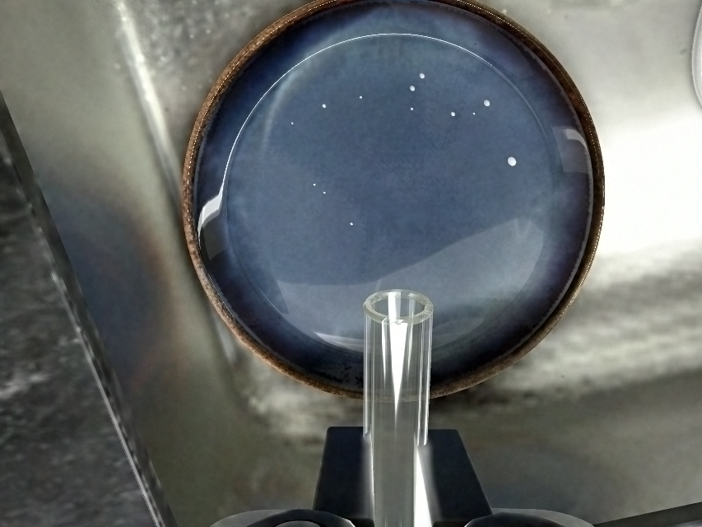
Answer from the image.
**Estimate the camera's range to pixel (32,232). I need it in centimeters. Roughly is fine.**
23 cm.

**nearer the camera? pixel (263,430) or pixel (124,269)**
Pixel (124,269).

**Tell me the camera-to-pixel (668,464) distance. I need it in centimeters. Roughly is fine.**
31 cm.

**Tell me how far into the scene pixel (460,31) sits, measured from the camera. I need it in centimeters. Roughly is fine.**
33 cm.

